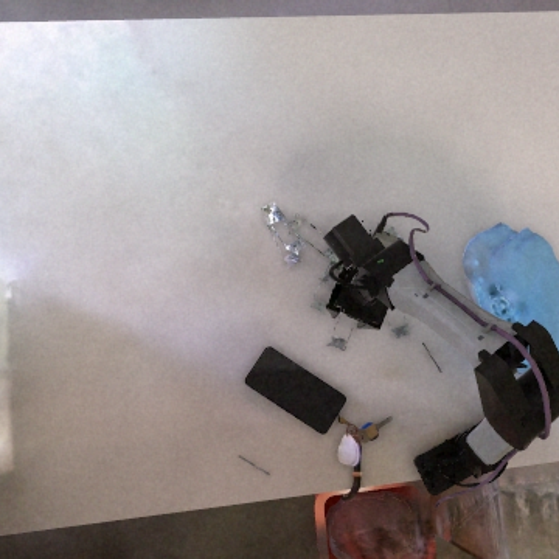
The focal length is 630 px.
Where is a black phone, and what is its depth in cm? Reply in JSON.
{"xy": [311, 402], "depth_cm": 106.8}
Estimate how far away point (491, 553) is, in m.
1.298
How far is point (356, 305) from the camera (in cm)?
100.8
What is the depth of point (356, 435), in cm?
106.5
